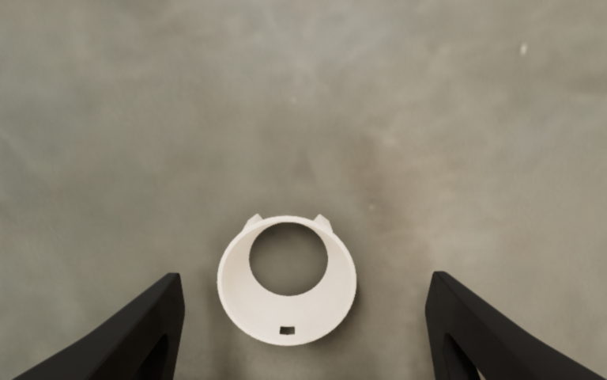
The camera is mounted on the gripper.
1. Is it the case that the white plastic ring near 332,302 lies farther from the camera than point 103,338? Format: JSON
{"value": true}
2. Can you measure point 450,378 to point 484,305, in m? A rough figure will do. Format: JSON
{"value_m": 0.02}
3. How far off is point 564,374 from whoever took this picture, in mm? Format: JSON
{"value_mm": 66}
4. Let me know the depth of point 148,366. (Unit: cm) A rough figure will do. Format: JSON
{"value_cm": 10}
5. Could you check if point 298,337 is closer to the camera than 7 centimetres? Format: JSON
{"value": false}
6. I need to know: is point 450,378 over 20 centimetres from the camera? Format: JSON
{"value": false}
